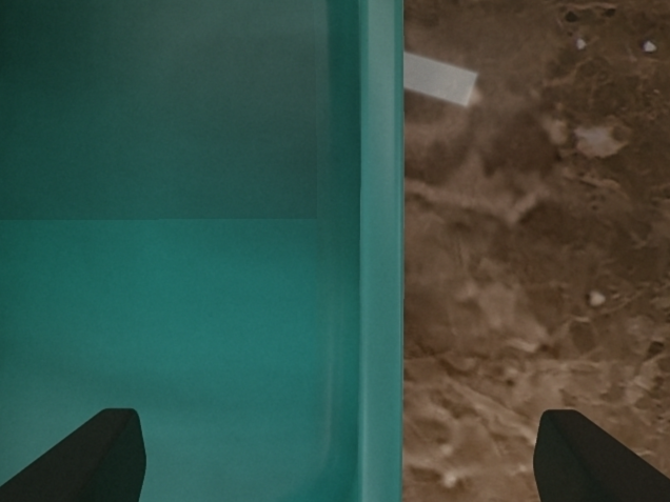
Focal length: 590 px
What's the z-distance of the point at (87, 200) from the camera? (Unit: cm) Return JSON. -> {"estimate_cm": 20.4}
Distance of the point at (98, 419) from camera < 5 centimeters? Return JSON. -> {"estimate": false}
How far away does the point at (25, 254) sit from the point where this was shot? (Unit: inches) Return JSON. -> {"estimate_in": 8.1}
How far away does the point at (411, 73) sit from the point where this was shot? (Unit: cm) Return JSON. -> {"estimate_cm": 20.1}
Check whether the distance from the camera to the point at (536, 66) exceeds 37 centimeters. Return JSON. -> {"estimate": false}
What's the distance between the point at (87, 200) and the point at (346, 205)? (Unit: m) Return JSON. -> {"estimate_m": 0.090}
